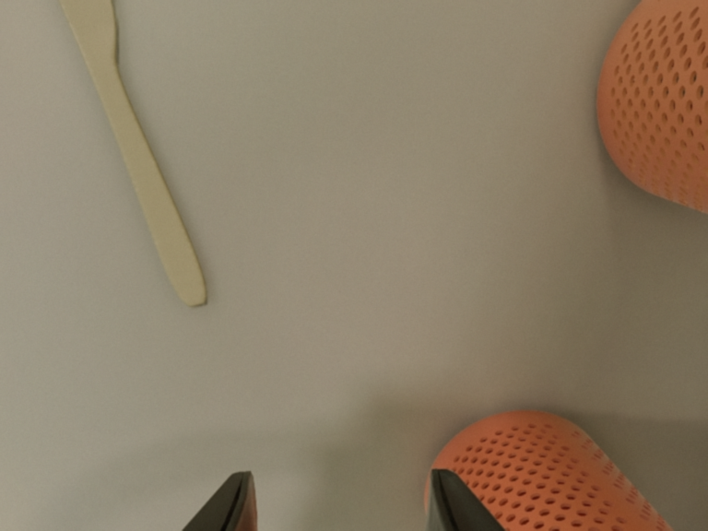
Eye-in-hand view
Measured from the camera, the farther of the point at x=623, y=119 and the point at x=526, y=413 is the point at x=526, y=413.
The depth offset of the point at x=684, y=180 relative to the point at x=218, y=497 is 8.8 cm.
From the viewpoint of this photo, the cream knife seen at x=100, y=62 is 19.1 cm away.
